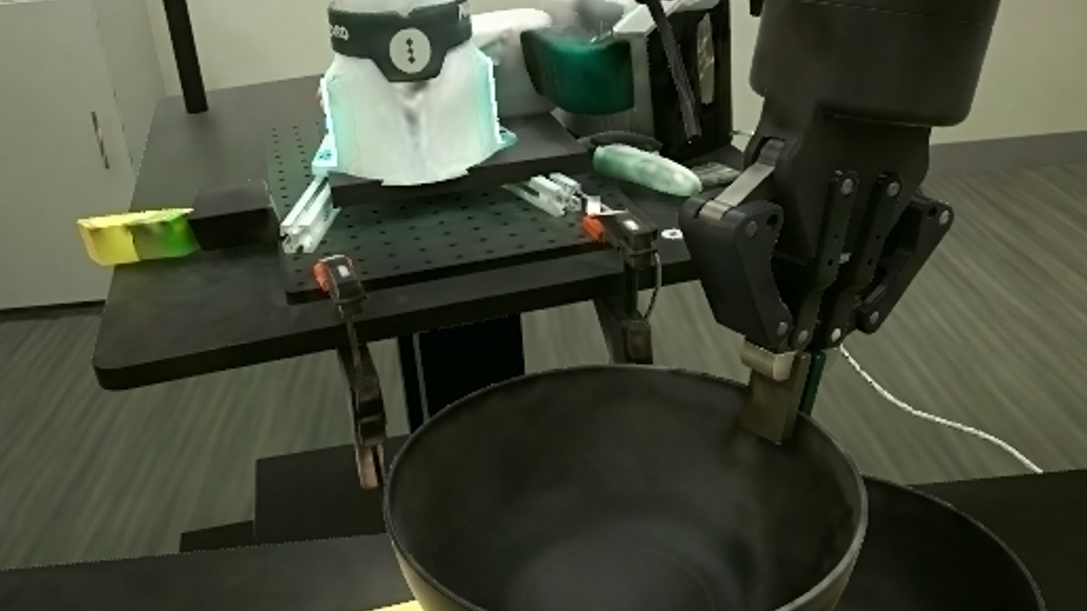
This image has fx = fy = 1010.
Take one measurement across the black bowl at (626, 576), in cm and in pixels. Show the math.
Real size ≈ 16.1 cm
Edge pixels: (392, 541), (861, 541)
Size in pixels = 861 − 392 = 469 px
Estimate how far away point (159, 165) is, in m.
1.120
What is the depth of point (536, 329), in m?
2.395
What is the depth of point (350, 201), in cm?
86.4
